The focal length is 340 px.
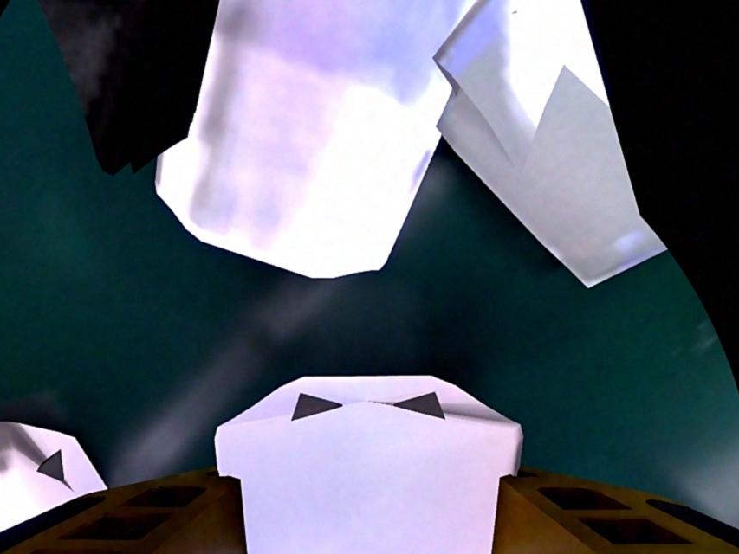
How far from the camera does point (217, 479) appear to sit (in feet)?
0.229

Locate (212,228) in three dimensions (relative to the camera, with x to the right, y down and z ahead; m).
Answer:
(-0.042, -0.013, 0.089)

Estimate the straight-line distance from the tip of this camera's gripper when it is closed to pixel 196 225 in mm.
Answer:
80

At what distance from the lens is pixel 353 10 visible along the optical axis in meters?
0.079

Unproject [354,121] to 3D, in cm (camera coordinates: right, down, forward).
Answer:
(-0.4, -3.8, 8.3)

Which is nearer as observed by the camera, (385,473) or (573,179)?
(385,473)

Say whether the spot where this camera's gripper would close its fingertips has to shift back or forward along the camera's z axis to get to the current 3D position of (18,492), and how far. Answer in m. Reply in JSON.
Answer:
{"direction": "forward", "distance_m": 0.023}

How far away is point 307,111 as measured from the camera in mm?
82

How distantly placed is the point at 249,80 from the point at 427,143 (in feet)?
0.157

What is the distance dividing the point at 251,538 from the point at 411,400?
4.5 cm

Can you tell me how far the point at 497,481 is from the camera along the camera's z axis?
0.072 metres

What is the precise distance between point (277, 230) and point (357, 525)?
0.069 m

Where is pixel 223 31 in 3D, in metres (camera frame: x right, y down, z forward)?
(-0.035, -0.058, 0.080)

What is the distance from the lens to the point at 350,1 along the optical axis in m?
0.078

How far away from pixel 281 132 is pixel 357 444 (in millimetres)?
72

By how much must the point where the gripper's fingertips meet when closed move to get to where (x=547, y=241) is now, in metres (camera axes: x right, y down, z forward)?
(0.049, -0.062, 0.008)

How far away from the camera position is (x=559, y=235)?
94 mm

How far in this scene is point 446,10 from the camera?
0.272ft

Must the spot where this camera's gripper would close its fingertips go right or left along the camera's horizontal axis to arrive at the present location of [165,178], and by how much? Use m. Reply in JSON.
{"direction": "left", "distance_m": 0.057}

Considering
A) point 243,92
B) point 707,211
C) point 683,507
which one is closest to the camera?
point 707,211

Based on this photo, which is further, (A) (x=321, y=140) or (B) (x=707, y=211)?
(A) (x=321, y=140)

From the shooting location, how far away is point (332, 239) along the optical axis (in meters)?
0.092

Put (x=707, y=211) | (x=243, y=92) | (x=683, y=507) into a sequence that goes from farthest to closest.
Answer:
(x=243, y=92), (x=683, y=507), (x=707, y=211)

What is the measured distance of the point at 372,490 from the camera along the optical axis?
0.208ft

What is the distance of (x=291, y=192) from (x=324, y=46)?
0.035 metres

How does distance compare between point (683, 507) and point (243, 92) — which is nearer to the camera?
point (683, 507)

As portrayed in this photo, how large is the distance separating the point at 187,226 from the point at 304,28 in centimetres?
5.8
